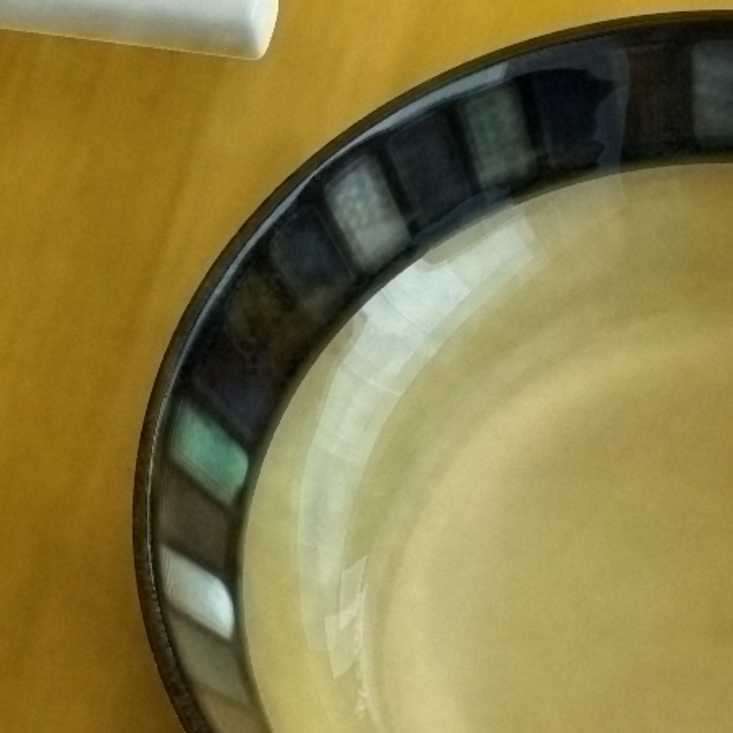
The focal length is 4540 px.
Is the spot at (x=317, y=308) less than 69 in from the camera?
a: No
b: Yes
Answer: b
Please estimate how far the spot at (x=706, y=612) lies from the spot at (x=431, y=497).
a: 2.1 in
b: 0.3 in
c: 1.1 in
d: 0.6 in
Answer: a
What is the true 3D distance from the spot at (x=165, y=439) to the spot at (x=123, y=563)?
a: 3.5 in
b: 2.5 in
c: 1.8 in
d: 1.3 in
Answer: b
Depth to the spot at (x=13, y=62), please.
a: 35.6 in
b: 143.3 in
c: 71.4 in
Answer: a
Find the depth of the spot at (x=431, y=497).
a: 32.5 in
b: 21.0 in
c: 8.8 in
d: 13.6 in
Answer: a
